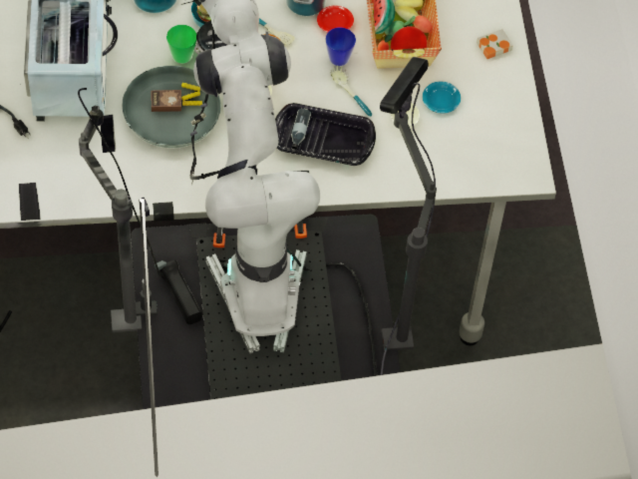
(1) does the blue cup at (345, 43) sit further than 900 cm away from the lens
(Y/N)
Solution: N
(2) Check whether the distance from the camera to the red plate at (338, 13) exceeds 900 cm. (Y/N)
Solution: N
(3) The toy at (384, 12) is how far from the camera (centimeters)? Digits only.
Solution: 511
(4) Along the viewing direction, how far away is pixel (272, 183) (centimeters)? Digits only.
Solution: 439
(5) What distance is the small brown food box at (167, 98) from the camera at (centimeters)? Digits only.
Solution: 503
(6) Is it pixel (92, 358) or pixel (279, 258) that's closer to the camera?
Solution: pixel (279, 258)
